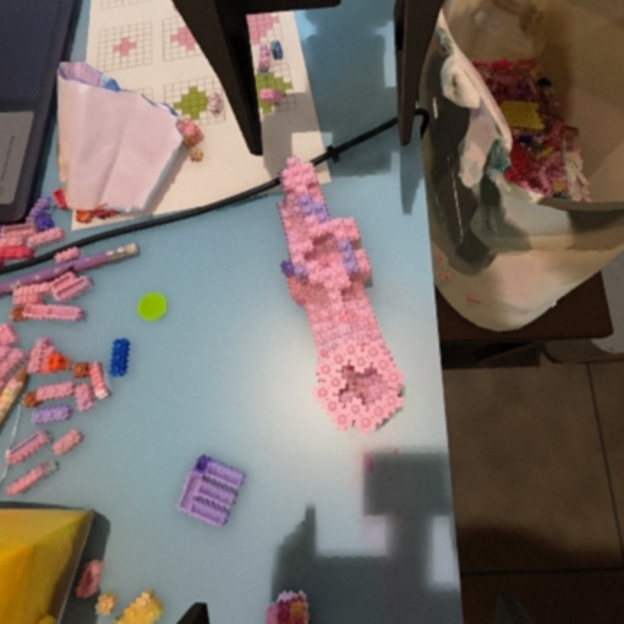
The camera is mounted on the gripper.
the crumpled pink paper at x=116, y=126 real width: 9.2 cm
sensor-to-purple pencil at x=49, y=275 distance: 25.8 cm
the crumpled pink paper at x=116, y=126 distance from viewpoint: 27.8 cm
